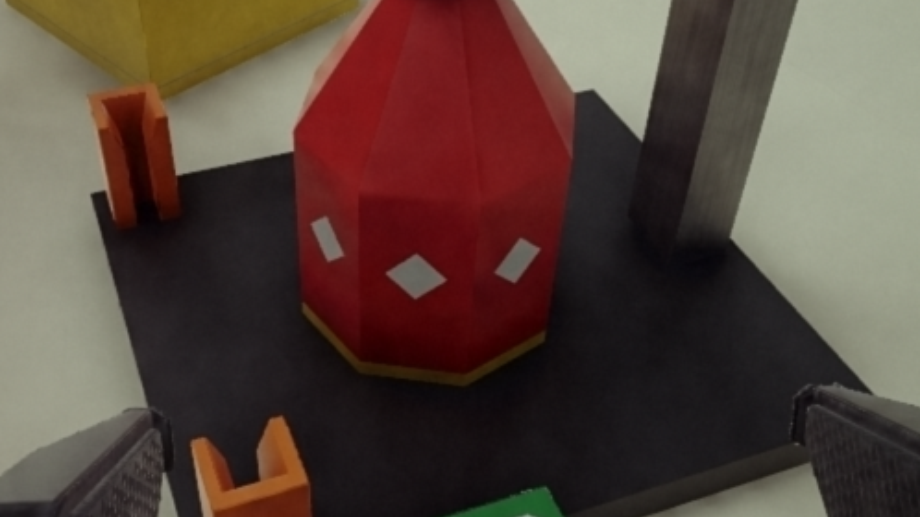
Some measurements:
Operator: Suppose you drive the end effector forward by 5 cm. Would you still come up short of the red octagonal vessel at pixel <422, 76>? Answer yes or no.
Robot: yes
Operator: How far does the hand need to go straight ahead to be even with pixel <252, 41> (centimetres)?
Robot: 25
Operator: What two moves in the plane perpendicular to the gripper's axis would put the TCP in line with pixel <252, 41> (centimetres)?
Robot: left: 5 / down: 3
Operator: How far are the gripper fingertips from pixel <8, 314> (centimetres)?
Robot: 18
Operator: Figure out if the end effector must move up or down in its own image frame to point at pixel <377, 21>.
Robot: up
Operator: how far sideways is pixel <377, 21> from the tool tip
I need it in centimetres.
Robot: left: 1
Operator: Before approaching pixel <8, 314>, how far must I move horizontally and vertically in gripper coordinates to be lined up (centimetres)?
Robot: left: 10 / down: 7
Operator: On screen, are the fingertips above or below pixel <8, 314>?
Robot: below
